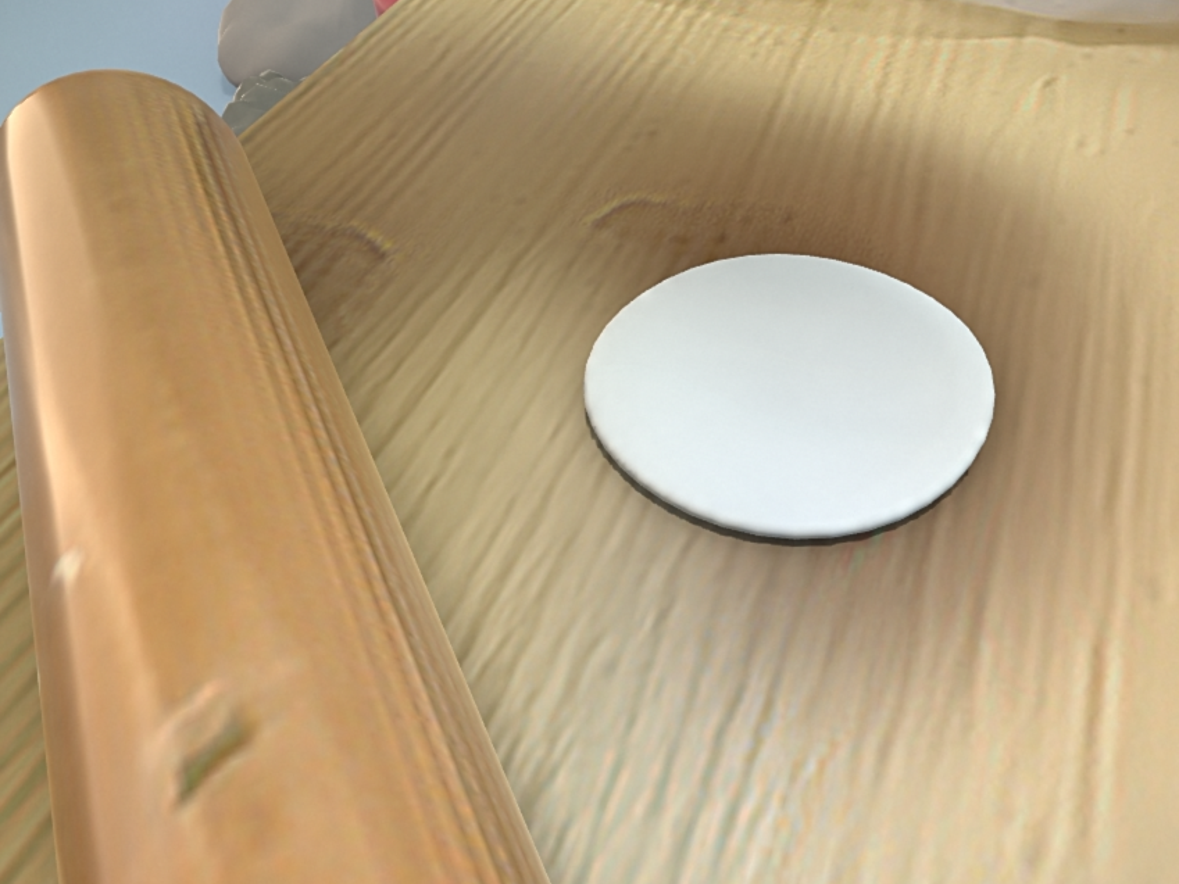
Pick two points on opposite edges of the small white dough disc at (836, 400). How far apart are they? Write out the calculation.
Actual size ≈ 5.0 cm
Endpoints: (584, 373), (992, 418)
Size in pixels = sqrt((992 - 584)^2 + (418 - 373)^2) = 410 px
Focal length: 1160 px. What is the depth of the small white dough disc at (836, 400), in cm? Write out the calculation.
Depth = focal length * actual size / size in pixels = 1160 * 5.0 / 410 = 14.1 cm
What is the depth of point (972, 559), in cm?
12.5
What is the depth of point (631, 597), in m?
0.122
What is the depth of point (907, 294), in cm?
15.3
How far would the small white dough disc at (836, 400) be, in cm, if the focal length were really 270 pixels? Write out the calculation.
Depth = focal length * actual size / size in pixels = 270 * 5.0 / 410 = 3.3 cm
